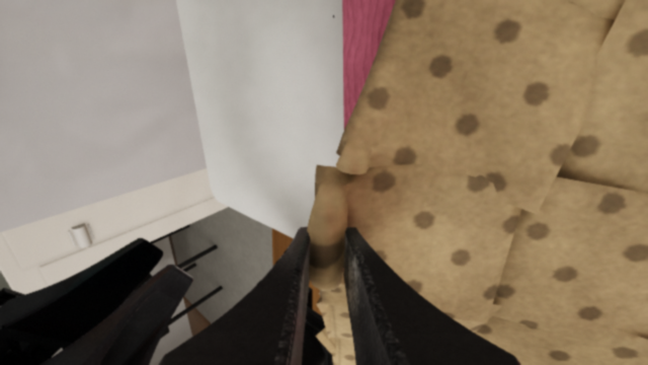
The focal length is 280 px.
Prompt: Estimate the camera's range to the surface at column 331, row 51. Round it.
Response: 31 centimeters.

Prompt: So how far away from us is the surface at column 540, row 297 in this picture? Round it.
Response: 13 centimeters.

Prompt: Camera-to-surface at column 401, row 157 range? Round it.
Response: 11 centimeters.

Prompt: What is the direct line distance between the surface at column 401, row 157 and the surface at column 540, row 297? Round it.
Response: 10 centimeters.

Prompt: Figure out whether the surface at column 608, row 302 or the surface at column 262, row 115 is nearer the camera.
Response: The surface at column 608, row 302.

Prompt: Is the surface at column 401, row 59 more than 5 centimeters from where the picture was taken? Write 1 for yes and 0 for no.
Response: 1

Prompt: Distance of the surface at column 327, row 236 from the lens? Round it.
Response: 9 centimeters.

